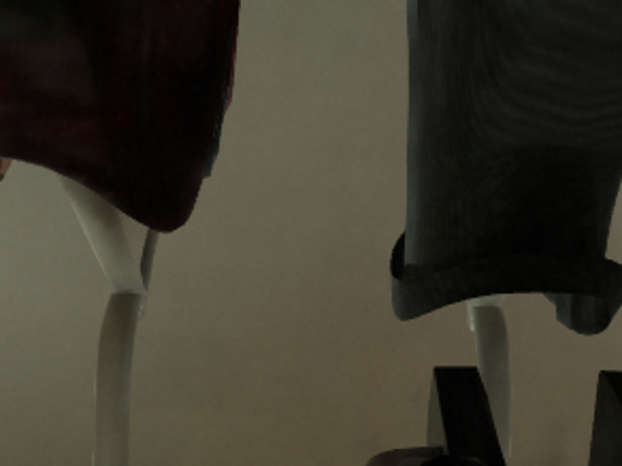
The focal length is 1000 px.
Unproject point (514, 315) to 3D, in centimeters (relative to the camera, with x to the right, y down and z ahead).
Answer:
(40.1, 16.3, 194.2)

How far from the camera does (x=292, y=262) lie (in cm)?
193.8

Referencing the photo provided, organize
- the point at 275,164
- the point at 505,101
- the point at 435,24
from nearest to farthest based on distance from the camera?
1. the point at 505,101
2. the point at 435,24
3. the point at 275,164

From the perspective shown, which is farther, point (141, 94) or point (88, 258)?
point (88, 258)

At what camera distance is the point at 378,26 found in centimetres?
191.9

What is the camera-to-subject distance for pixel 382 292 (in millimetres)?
1940

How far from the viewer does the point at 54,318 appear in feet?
6.379

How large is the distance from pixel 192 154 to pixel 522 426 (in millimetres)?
1876

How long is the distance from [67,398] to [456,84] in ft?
6.266

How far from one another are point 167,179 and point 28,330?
6.134ft

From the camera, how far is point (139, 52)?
12.6 cm

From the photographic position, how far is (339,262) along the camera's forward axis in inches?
76.31

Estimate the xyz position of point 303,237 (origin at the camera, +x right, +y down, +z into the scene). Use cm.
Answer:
(-1.4, 0.9, 193.6)

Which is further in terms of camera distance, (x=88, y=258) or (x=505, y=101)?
(x=88, y=258)

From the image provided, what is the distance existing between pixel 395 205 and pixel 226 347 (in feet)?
1.401

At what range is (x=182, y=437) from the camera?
1954 mm

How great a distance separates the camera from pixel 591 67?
0.114m
